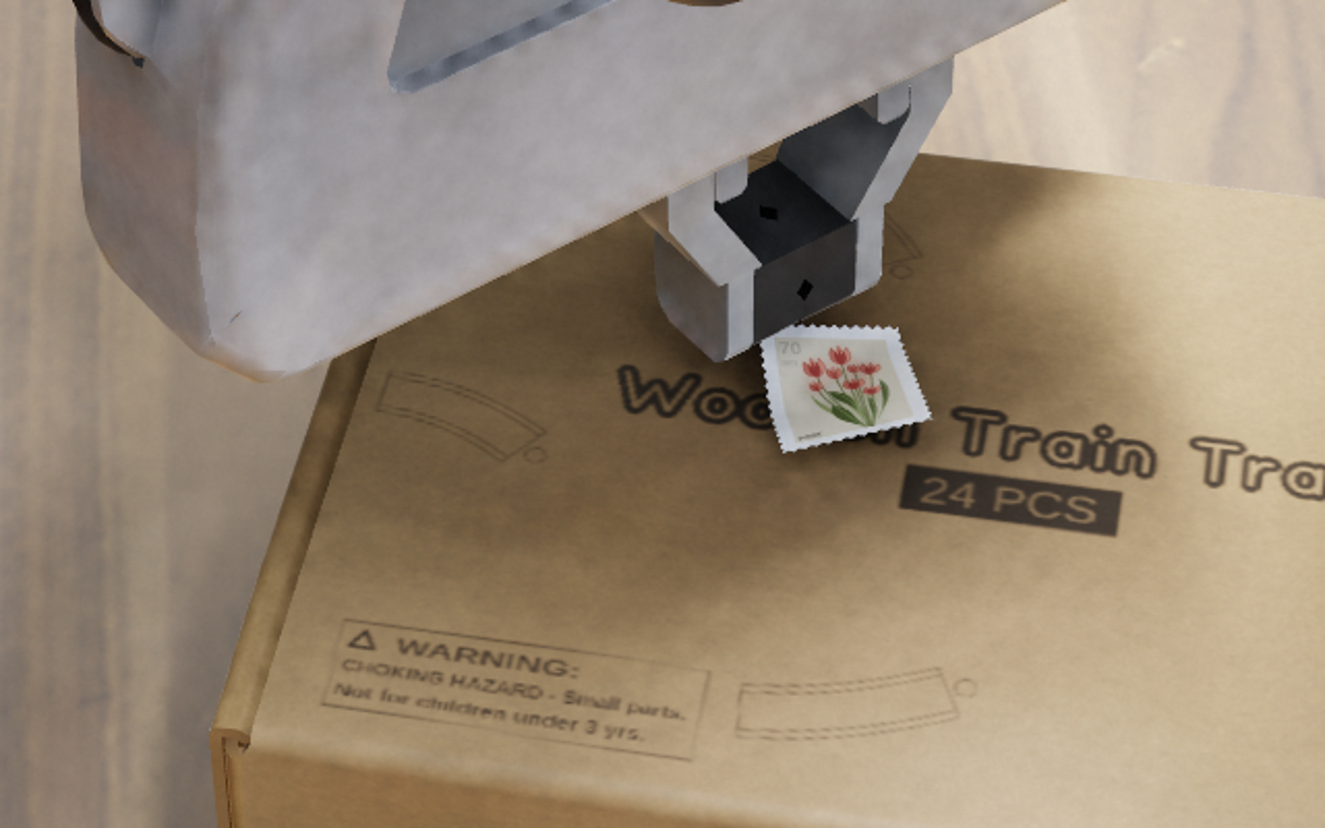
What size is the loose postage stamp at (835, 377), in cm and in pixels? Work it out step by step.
Physical size: about 2.2 cm
Edge pixels: (768, 394), (906, 361)
Size in pixels = sqrt((906 - 768)^2 + (394 - 361)^2) = 142 px
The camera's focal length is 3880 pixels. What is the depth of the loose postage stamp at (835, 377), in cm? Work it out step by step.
Depth = focal length * physical size / size in pixels = 3880 * 2.2 / 142 = 60.1 cm
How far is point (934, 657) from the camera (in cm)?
53.7
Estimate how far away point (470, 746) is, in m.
0.53
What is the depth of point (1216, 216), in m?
0.61
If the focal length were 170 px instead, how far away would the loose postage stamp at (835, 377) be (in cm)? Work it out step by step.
Depth = focal length * physical size / size in pixels = 170 * 2.2 / 142 = 2.6 cm
